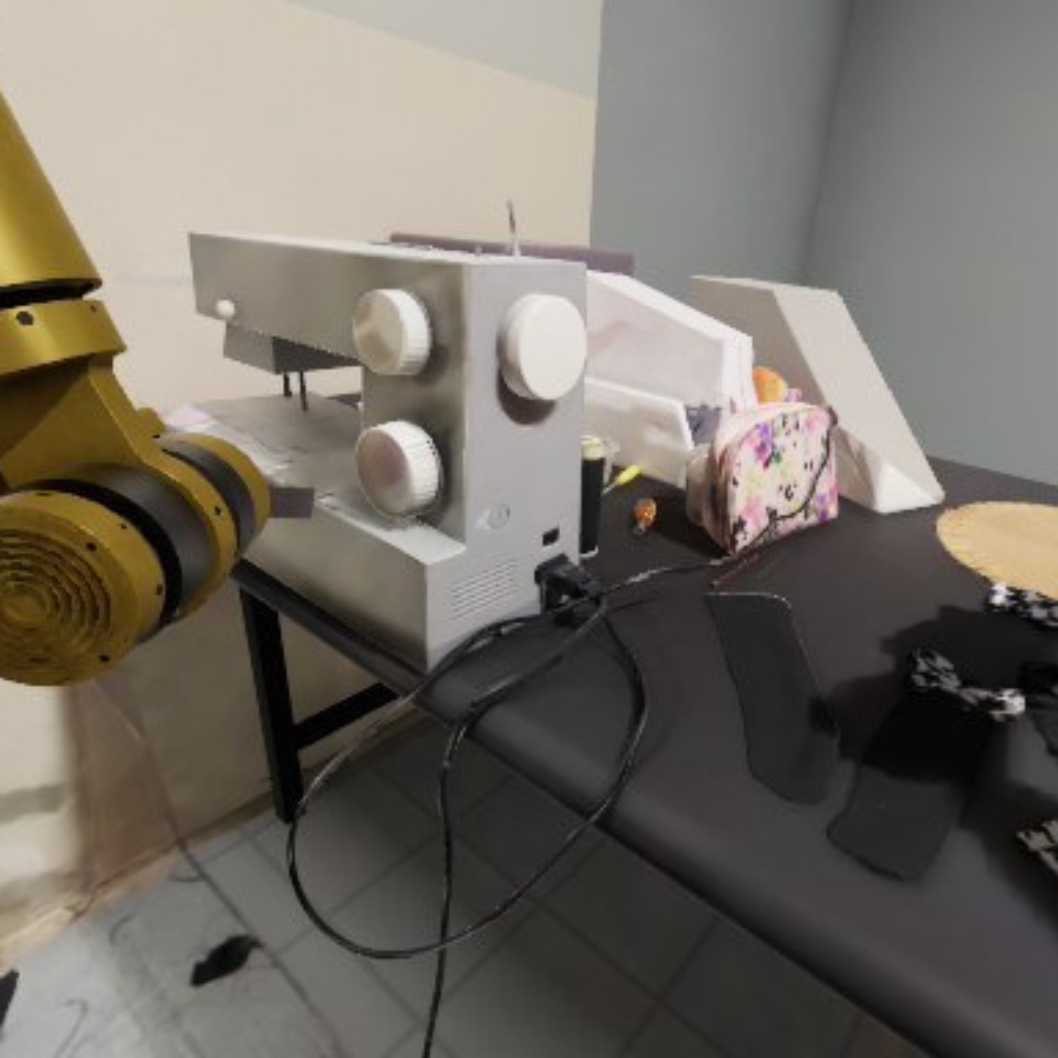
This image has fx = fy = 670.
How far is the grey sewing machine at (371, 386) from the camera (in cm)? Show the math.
Actual span: about 29.1 cm
Opposite edges: (371, 240), (371, 641)
Span in pixels = 641 - 240 = 401 px
Distance = focal length * actual span / span in pixels = 670 * 29.1 / 401 = 48.6 cm
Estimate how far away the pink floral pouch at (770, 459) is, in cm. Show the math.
Actual span: about 15.0 cm
Opposite edges: (770, 402), (770, 542)
Span in pixels = 542 - 402 = 140 px
Distance = focal length * actual span / span in pixels = 670 * 15.0 / 140 = 71.8 cm
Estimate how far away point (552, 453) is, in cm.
52.6
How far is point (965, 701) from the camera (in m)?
0.500
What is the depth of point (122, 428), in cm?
29.2
